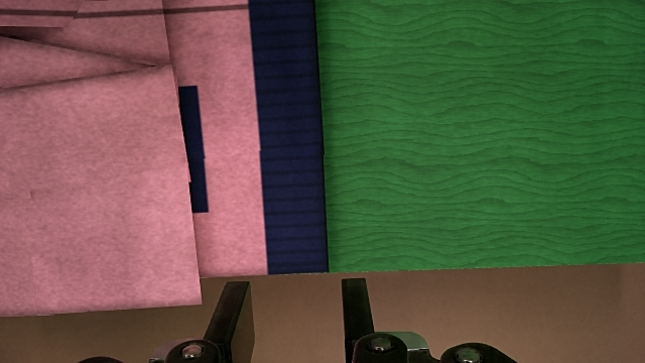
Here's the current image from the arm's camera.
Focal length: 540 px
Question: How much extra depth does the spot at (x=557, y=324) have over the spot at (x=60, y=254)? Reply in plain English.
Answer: Seen from the camera, the spot at (x=557, y=324) lies further off than the spot at (x=60, y=254) by about 4.0 inches.

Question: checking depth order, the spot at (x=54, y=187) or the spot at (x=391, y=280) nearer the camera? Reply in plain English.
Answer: Comparing how far the spot at (x=54, y=187) and the spot at (x=391, y=280) are from the camera, the nearer is the spot at (x=54, y=187).

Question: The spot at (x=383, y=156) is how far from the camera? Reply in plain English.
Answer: The photo places the spot at (x=383, y=156) at a depth of 10.9 inches.

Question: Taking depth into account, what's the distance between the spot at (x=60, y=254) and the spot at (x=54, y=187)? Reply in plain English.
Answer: In the real scene, the spot at (x=60, y=254) and the spot at (x=54, y=187) are separated by 1.4 inches, point to point.

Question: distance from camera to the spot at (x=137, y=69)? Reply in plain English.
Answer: From the lens, the spot at (x=137, y=69) is about 9.9 inches away.

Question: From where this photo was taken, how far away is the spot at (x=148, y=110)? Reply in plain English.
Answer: Relative to the camera, the spot at (x=148, y=110) sits at a depth of 10.1 inches.

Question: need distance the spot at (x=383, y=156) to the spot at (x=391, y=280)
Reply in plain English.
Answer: Measured in 3D, the distance from the spot at (x=383, y=156) to the spot at (x=391, y=280) is 4.9 inches.

